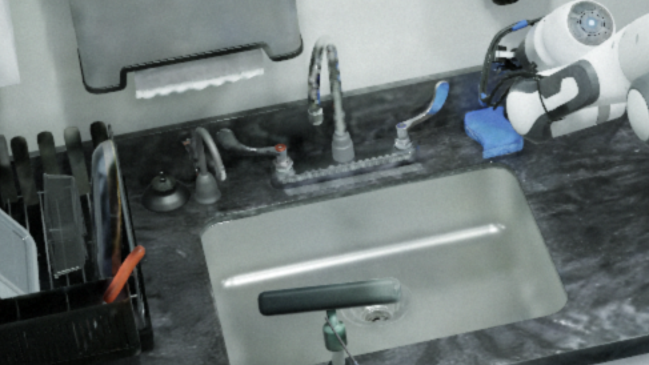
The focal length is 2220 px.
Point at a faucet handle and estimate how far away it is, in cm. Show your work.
Location: (437, 96)
Opposite edges: (398, 137), (449, 85)
Size in the image = √((449 − 398)² + (137 − 85)²) = 73 px
Real size ≈ 12.2 cm
Distance = focal length × real size / size in the image = 2220 × 12.2 / 73 = 371.0 cm
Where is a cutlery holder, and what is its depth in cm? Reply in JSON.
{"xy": [48, 340], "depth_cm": 332.0}
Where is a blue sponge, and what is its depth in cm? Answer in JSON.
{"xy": [504, 139], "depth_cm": 369.6}
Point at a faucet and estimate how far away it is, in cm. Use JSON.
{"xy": [325, 43], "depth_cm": 348.0}
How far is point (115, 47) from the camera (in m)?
3.326
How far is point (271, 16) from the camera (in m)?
3.358
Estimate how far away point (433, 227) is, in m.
3.740
